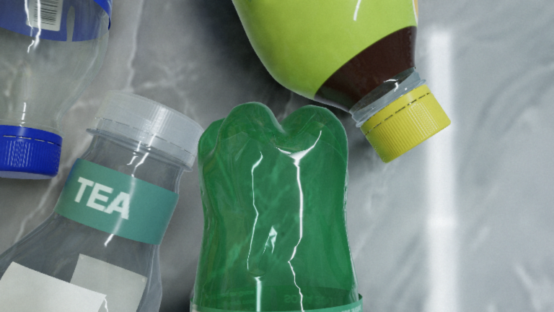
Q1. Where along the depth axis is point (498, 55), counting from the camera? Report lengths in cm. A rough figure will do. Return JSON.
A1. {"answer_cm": 21}

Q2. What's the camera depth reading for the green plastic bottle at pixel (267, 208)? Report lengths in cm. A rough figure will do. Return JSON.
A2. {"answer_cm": 13}

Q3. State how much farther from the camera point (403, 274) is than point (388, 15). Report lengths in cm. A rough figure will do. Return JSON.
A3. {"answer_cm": 4}

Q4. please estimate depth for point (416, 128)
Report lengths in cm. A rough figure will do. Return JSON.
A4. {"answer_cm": 15}

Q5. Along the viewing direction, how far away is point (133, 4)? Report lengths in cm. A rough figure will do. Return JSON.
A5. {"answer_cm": 20}

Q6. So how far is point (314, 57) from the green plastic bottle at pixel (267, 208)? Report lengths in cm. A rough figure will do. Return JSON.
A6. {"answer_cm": 6}

